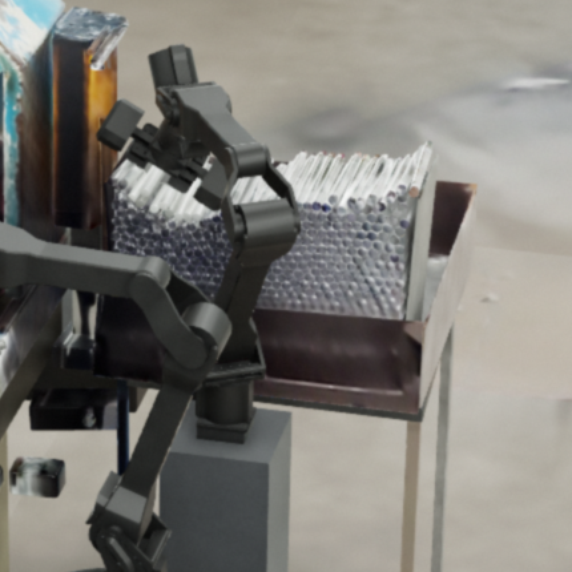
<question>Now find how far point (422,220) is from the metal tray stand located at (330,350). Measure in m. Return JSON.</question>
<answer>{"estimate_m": 0.21}</answer>
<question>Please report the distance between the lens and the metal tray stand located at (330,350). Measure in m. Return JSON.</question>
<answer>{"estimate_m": 4.43}</answer>
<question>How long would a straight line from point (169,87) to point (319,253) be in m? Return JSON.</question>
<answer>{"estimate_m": 0.32}</answer>
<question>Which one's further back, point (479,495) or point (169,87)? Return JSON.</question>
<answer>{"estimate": "point (479,495)"}</answer>
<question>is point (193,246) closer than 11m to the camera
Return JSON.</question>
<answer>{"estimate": true}</answer>
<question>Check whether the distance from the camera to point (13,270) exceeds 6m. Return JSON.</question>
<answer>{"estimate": false}</answer>
